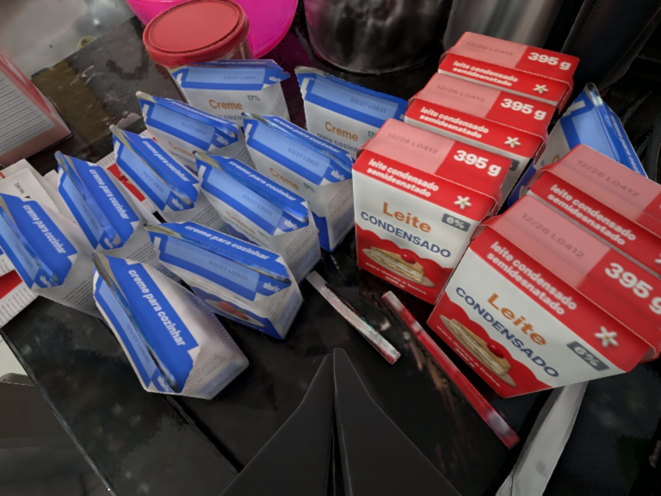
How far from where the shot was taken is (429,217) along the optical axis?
0.519 feet

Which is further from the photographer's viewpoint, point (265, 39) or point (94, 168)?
point (265, 39)

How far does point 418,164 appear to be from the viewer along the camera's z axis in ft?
0.51

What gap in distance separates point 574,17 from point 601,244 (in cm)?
17.9

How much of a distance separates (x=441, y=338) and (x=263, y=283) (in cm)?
13.2

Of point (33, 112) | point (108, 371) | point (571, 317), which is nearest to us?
point (571, 317)

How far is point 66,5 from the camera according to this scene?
789 mm

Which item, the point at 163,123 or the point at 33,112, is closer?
the point at 163,123

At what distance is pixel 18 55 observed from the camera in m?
0.76

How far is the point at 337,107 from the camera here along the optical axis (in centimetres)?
22.1

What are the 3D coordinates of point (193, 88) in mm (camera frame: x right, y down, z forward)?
(-103, -120, 248)

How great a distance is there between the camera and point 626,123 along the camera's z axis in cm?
30.4

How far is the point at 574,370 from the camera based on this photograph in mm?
130

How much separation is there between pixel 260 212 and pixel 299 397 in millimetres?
125

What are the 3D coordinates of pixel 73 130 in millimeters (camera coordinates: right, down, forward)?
(-291, -133, 376)

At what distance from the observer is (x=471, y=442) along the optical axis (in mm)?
199

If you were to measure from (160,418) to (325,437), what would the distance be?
0.20 metres

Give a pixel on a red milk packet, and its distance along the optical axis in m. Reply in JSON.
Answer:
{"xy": [575, 177], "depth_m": 0.144}
